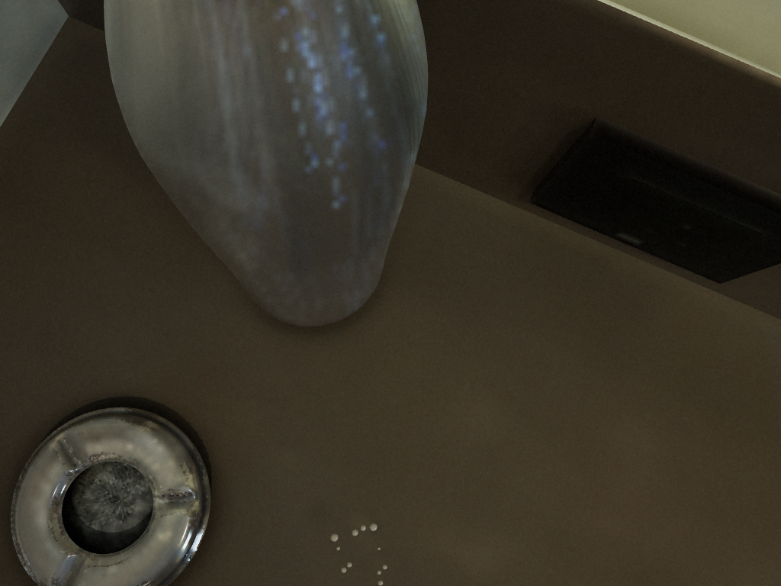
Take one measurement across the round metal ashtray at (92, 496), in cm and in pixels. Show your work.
Physical size ≈ 9.8 cm
Edges: (13, 496), (210, 496)
Size in pixels = 210 - 13 = 197 px
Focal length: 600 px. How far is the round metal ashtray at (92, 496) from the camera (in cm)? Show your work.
Depth = focal length · physical size / size in pixels = 600 · 9.8 / 197 = 29.8 cm
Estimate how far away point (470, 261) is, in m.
0.38
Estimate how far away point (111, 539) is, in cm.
32.8
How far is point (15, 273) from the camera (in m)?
0.35
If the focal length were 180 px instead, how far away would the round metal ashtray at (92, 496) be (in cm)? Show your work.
Depth = focal length · physical size / size in pixels = 180 · 9.8 / 197 = 9.0 cm
